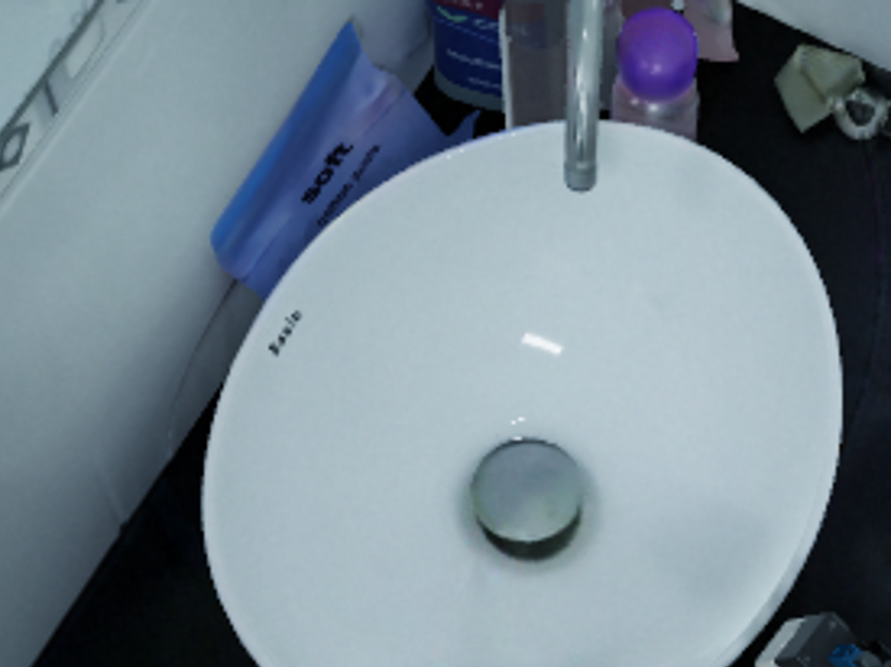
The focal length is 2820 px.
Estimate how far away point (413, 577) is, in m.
1.637
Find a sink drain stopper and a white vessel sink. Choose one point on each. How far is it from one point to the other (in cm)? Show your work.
Sink drain stopper: at (526, 480), depth ≈ 167.6 cm
White vessel sink: at (691, 480), depth ≈ 166.8 cm
Gap in the image plane ≈ 9.8 cm
Depth gap = 167.6 − 166.8 = 0.8 cm
Total distance = √(gap in the image plane² + depth gap²) = √(9.8² + 0.8²) = 9.8 cm
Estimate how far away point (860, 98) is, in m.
1.808
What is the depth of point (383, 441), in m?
1.660
